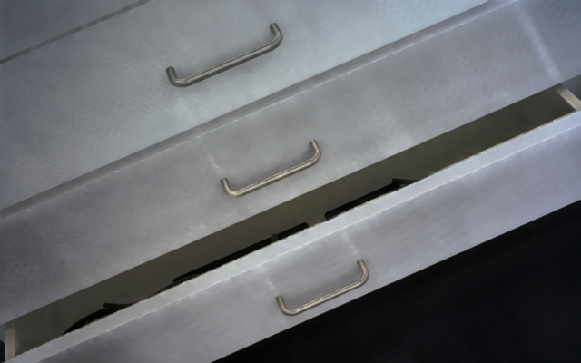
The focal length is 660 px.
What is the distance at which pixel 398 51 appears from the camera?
2.125 feet

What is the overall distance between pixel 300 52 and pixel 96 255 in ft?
1.010

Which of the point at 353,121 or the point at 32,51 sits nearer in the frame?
the point at 32,51

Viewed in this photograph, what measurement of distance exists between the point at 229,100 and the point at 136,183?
12.6 centimetres

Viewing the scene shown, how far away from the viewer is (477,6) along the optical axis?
66.0 cm

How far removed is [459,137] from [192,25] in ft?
1.501

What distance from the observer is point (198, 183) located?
2.239ft

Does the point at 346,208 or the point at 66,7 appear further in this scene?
the point at 346,208

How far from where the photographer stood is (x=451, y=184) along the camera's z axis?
28.03 inches

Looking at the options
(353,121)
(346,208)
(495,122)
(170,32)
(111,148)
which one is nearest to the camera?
(170,32)

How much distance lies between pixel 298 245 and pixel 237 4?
26.5cm

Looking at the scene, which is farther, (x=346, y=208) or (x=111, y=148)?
(x=346, y=208)

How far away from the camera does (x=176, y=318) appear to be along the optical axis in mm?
717

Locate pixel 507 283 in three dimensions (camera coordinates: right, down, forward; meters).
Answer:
(0.295, 0.138, 0.893)

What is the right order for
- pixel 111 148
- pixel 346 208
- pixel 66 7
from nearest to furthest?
pixel 66 7
pixel 111 148
pixel 346 208

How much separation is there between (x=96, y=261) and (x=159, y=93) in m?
0.217

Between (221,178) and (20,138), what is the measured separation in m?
0.199

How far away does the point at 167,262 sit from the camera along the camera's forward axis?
0.883 m

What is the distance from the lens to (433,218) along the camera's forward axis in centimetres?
74.2

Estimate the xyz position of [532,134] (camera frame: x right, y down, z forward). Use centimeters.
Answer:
(26.5, -5.1, 72.0)

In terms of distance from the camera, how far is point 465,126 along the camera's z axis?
90.5cm

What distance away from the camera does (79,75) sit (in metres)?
0.569

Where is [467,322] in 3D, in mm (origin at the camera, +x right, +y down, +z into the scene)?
(235, 187, 871)
